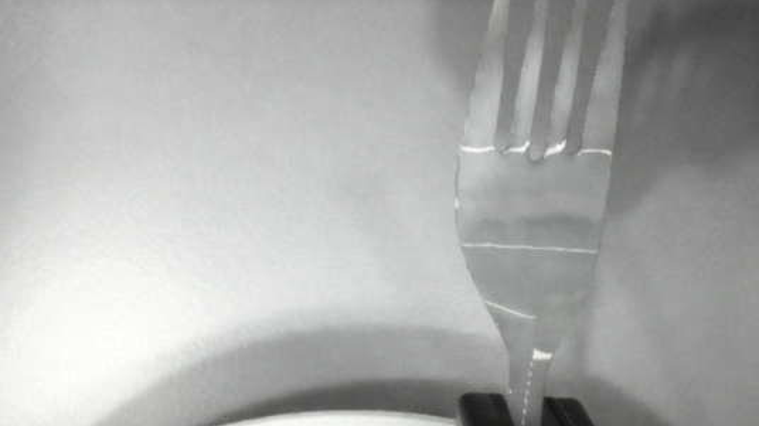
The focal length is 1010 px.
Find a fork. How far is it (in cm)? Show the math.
Location: (540, 280)
Edges: (456, 222), (601, 239)
Size in the image = √((601 − 456)² + (239 − 222)²) = 146 px
Real size ≈ 2.3 cm
Distance from the camera = focal length × real size ÷ size in the image = 1010 × 2.3 ÷ 146 = 15.9 cm
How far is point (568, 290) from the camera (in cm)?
15.8
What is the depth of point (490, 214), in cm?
16.2
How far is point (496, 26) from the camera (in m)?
0.15
